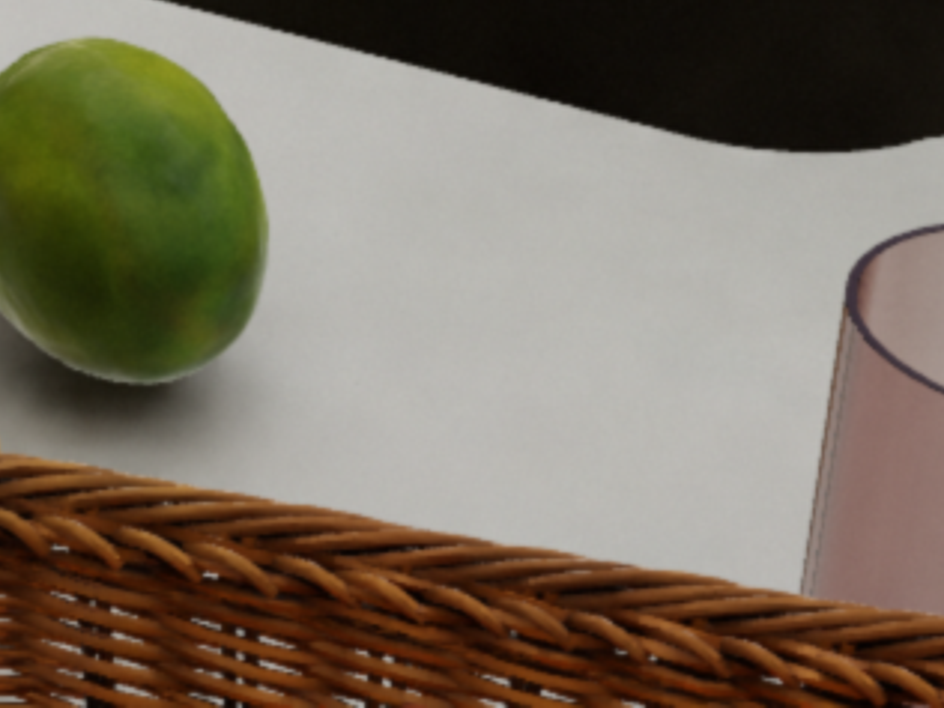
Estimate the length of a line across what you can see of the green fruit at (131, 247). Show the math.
Physical span: about 7.6 cm
Endpoints: (33, 51), (194, 371)
Apparent span = sqrt((194 - 33)^2 + (371 - 51)^2) = 358 px
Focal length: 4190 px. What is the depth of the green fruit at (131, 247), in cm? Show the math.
Distance = focal length * physical span / apparent span = 4190 * 7.6 / 358 = 88.9 cm
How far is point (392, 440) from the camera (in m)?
0.879
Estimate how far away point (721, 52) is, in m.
1.524
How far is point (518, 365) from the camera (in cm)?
90.8
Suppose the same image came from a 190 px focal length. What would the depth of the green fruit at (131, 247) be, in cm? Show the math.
Distance = focal length * physical span / apparent span = 190 * 7.6 / 358 = 4.0 cm
